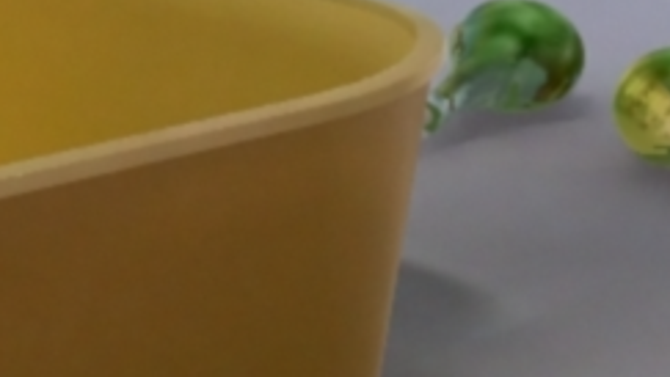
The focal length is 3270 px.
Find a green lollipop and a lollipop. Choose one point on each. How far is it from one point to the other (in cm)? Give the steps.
Green lollipop: at (505, 53), depth ≈ 71.9 cm
Lollipop: at (660, 125), depth ≈ 67.8 cm
Gap in the image plane ≈ 3.8 cm
Depth gap = 71.9 − 67.8 = 4.1 cm
Distance = √(gap in the image plane² + depth gap²) = √(3.8² + 4.1²) = 5.6 cm
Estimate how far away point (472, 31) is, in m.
0.72
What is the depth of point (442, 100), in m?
0.70
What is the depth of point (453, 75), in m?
0.71
